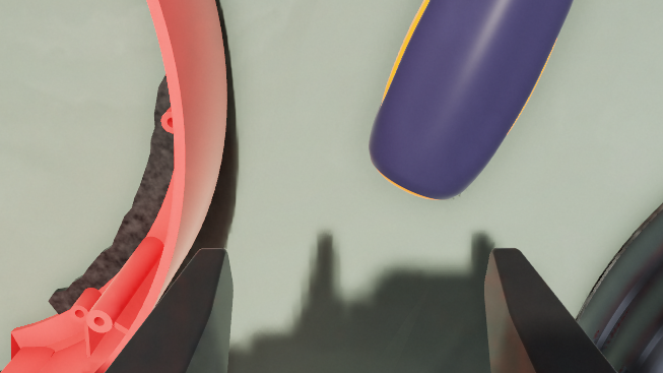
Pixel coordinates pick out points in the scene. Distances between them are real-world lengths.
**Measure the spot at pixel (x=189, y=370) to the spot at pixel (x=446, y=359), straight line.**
6.2 in.

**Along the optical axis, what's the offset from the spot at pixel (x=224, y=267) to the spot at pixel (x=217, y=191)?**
4.4 in.

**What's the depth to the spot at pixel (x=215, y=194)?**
8.7 in.

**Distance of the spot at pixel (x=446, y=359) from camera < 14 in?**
Yes.

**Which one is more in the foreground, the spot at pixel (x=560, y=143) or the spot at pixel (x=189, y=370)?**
The spot at pixel (x=189, y=370).

